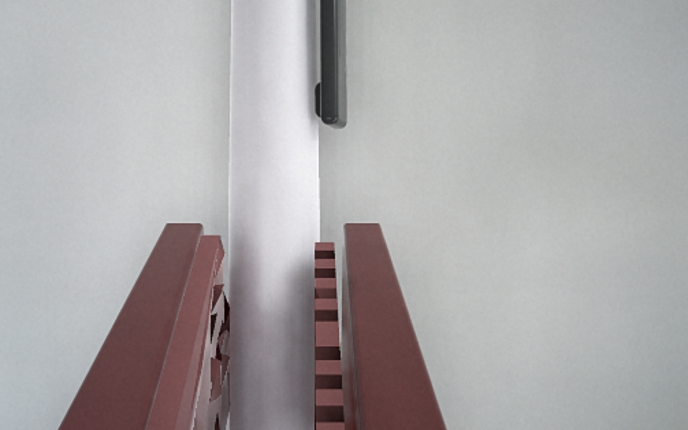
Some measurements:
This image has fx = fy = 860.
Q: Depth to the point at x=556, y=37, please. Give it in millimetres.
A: It's 126 mm away.
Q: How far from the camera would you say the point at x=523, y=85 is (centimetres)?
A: 12.5 cm or so.
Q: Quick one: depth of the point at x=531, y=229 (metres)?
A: That's 0.123 m.
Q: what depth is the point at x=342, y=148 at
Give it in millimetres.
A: About 123 mm.
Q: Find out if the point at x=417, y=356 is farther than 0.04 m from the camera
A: yes
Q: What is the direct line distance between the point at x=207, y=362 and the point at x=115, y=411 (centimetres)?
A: Approximately 1.4 cm.
